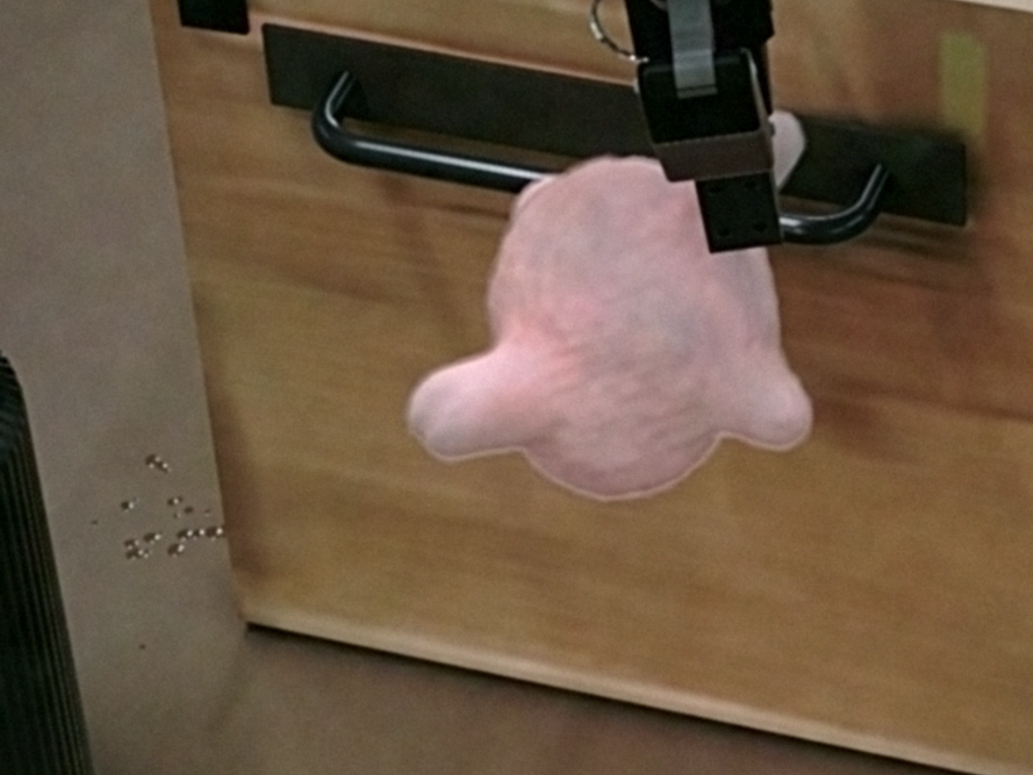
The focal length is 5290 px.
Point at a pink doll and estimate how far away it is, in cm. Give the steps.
Location: (632, 388)
Opposite edges: (410, 392), (774, 280)
Apparent size = √((774 − 410)² + (392 − 280)²) = 381 px
True size ≈ 9.9 cm
Depth = focal length × true size / apparent size = 5290 × 9.9 / 381 = 137.5 cm
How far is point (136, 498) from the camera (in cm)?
176.9
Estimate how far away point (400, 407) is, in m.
1.621
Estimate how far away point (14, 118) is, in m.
1.913
